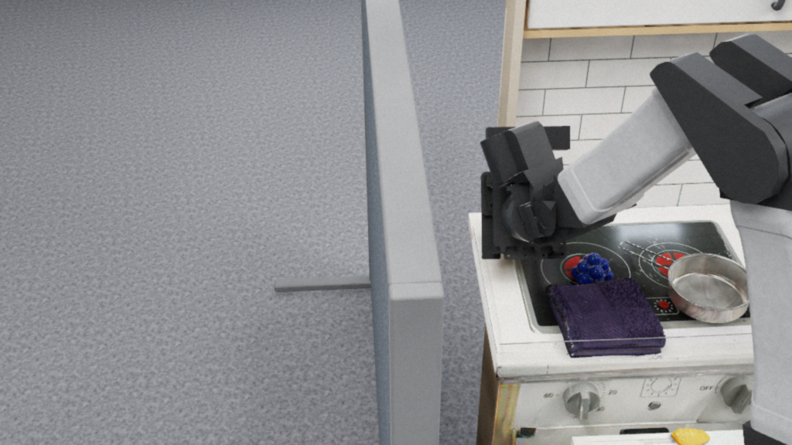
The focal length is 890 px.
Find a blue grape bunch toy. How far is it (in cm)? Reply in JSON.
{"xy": [587, 271], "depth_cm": 105.8}
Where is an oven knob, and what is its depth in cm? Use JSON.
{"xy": [739, 388], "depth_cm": 100.2}
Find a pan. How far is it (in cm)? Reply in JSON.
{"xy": [713, 283], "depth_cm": 106.1}
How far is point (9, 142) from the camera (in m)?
2.556
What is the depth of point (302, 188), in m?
2.360
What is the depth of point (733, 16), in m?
0.967
